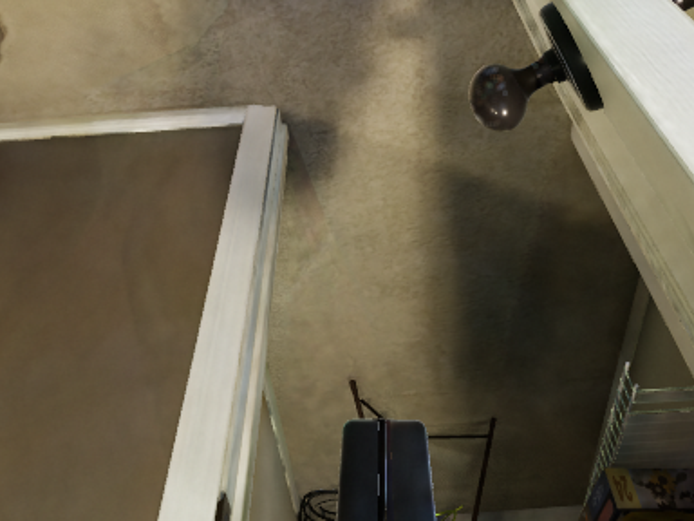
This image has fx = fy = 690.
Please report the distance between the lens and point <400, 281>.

It's roughly 169.9 centimetres from the lens.

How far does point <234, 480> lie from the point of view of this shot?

Approximately 77.2 centimetres.

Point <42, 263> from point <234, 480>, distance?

approx 50.8 centimetres

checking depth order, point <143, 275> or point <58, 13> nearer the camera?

Point <143, 275> is closer.

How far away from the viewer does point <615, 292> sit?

Looks like 172.9 centimetres.

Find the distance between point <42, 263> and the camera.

Roughly 106.7 centimetres.

